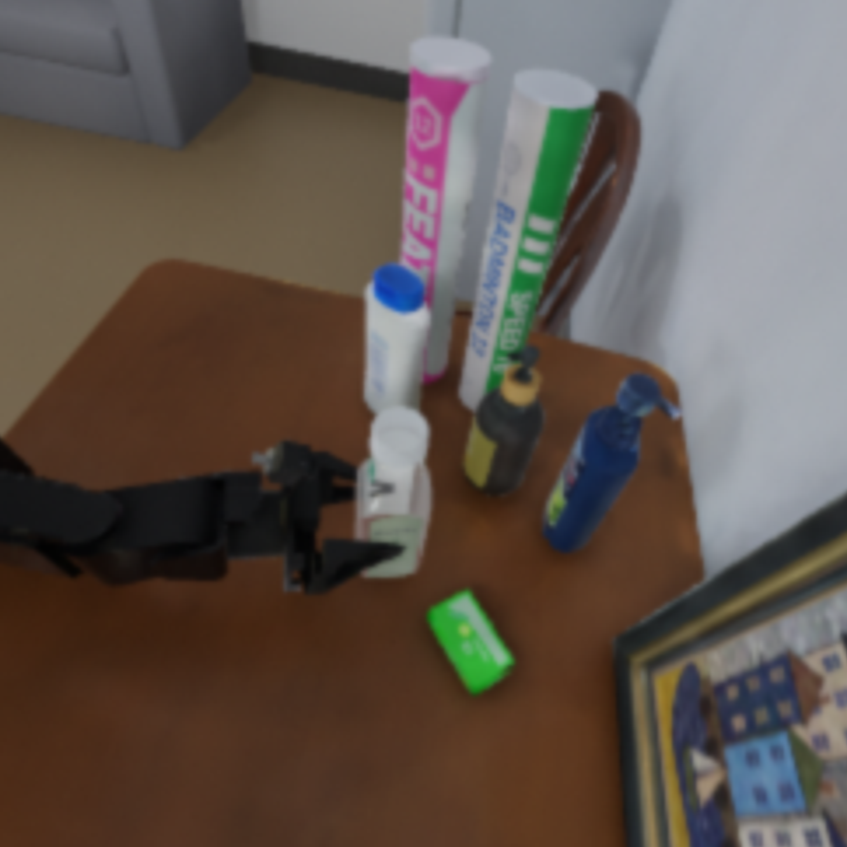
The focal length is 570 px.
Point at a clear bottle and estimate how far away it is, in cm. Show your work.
Pixel: (397, 498)
Edge pixels: (357, 514), (429, 514)
Size in the image = 429 - 357 = 72 px
Actual size ~ 5.9 cm
Depth = focal length * actual size / size in the image = 570 * 5.9 / 72 = 46.7 cm
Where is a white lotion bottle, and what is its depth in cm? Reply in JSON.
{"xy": [397, 302], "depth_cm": 57.6}
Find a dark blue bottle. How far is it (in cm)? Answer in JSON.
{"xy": [593, 484], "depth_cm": 53.0}
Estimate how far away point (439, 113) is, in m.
0.503
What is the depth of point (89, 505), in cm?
44.0
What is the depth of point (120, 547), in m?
0.431
